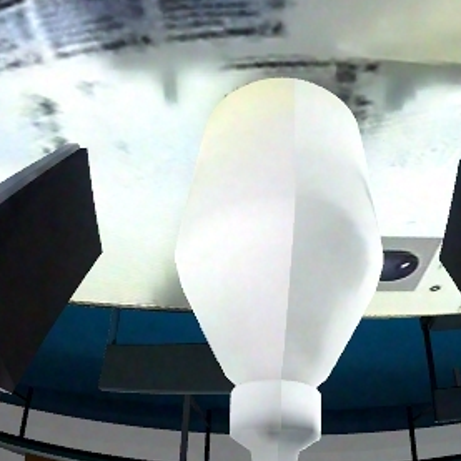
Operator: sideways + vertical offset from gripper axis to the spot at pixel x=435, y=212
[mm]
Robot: Move 98 mm to the right and 60 mm down.
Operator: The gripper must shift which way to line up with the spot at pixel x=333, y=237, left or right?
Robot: I'm going with right.
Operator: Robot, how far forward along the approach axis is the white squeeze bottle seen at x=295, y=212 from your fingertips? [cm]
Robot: Around 1.8 cm forward.
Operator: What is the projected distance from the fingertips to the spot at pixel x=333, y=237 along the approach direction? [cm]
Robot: That'd be 1.6 cm.
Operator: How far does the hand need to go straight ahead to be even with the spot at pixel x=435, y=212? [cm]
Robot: Something like 13.0 cm.
